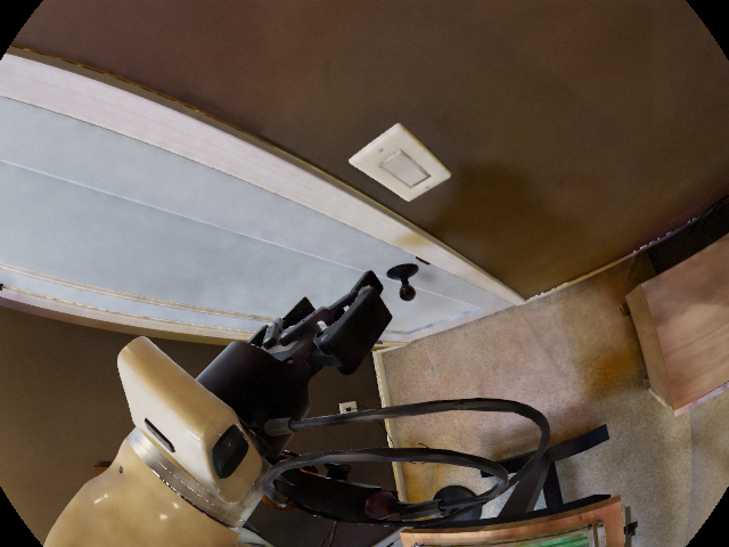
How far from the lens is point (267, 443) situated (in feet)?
0.467

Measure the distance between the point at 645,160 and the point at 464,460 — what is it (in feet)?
2.052

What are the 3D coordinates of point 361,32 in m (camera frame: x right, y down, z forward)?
(-0.002, -0.189, 0.173)

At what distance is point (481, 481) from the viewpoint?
43.79 inches

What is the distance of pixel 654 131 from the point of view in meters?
0.265

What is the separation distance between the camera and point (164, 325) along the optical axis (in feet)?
2.263

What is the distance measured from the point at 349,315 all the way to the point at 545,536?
0.707m

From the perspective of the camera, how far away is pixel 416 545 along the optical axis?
0.538 metres

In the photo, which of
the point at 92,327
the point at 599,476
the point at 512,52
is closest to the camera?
the point at 512,52

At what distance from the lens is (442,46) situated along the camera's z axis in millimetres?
189

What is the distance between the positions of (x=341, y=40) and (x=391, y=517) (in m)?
1.850

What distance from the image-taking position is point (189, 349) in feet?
2.954

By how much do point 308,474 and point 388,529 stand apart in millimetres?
1606

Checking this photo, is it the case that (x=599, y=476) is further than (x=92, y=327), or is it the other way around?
(x=599, y=476)

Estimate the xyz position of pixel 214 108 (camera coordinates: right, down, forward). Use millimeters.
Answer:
(-136, -149, 210)

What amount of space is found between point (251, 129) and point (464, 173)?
0.268 meters

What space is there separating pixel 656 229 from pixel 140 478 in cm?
134.9

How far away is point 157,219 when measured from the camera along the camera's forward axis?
337 millimetres

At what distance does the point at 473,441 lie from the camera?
3.964ft

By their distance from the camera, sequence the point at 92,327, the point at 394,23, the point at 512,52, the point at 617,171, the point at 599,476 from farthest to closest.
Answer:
1. the point at 599,476
2. the point at 92,327
3. the point at 617,171
4. the point at 512,52
5. the point at 394,23

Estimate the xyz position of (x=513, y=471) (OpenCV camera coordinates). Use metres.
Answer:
(0.644, 0.856, 0.940)

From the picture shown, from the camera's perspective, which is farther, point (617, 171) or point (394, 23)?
point (617, 171)

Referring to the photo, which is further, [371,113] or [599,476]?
[599,476]
